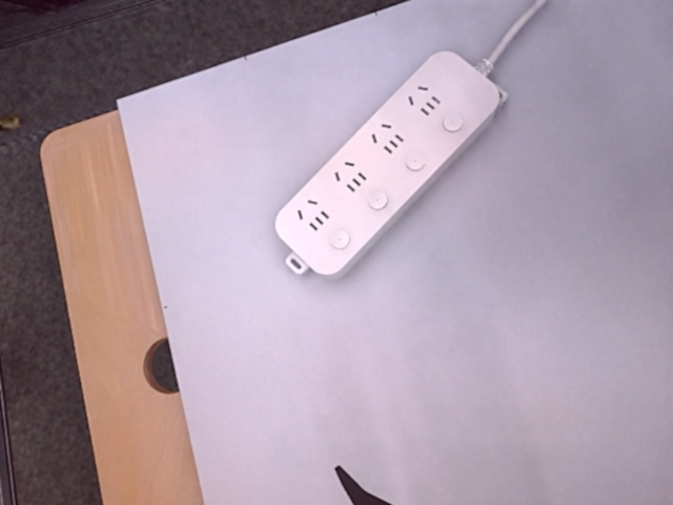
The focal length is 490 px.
the point at (179, 172) depth (from camera) ... 0.440 m
the white power strip @ (413, 117) observed depth ... 0.390 m
viewer distance to the point at (553, 477) ... 0.367 m
the point at (404, 251) camera depth ... 0.405 m
measured depth of the point at (215, 76) ... 0.451 m
